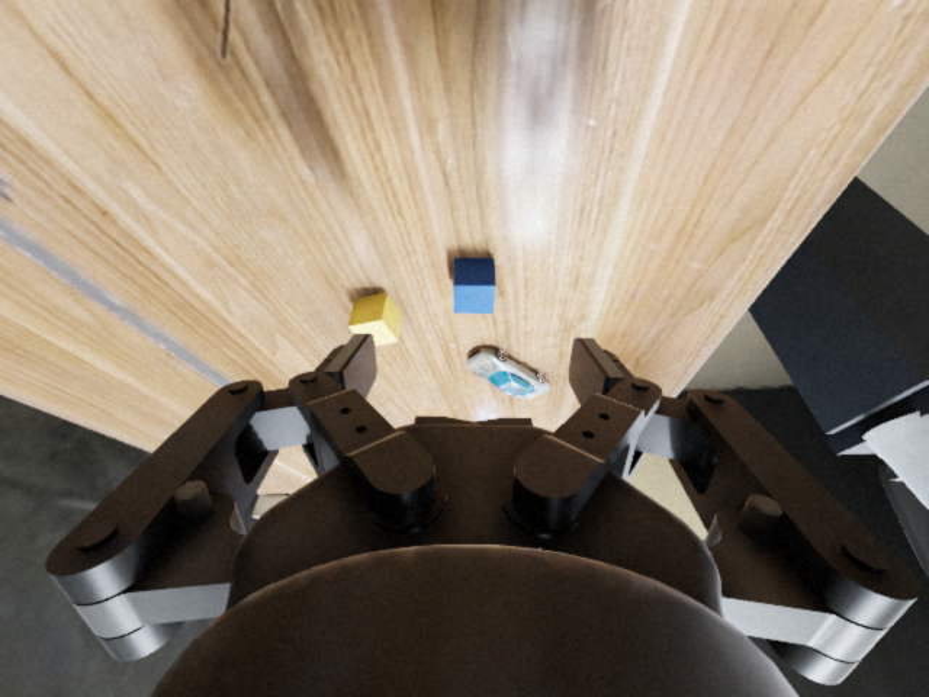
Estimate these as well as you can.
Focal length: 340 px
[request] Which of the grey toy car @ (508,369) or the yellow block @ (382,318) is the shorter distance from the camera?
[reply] the yellow block
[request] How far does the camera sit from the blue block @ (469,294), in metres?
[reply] ~0.209 metres
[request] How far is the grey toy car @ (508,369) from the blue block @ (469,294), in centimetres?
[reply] ~11.1 centimetres
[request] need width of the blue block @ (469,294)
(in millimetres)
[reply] ~25 millimetres
